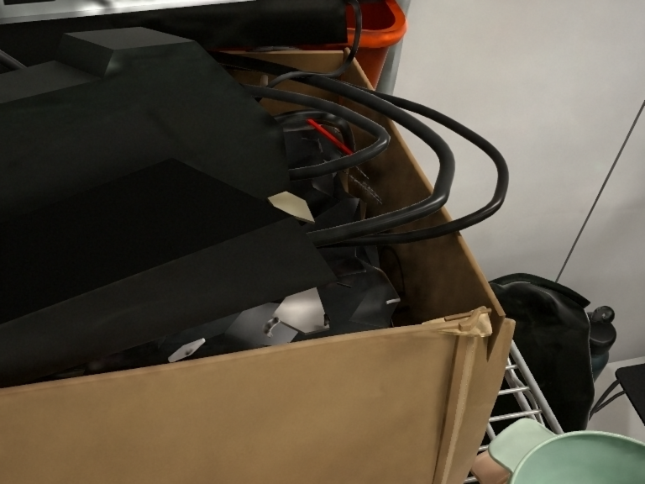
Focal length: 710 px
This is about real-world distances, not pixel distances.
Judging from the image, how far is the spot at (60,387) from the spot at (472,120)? About 75.7 centimeters.
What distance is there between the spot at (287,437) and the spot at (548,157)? About 82.0 centimeters.
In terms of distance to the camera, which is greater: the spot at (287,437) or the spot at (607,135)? The spot at (607,135).
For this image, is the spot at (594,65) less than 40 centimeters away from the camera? No.
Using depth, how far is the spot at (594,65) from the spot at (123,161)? About 79.4 centimeters.
